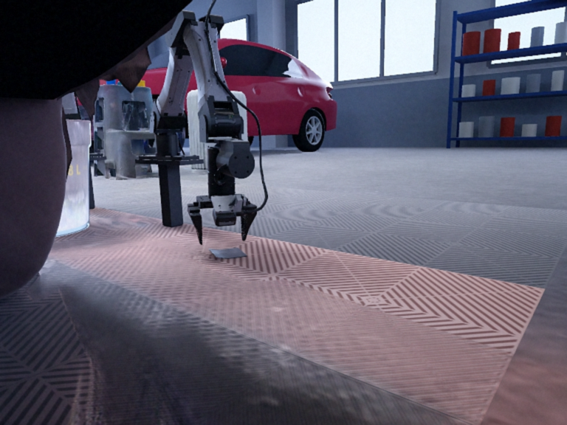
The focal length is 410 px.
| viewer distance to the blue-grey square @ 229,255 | 89.0 cm |
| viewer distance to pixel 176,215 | 119.2 cm |
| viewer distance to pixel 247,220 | 89.7 cm |
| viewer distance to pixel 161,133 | 114.2 cm |
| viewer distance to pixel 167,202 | 117.5 cm |
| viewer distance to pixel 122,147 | 256.5 cm |
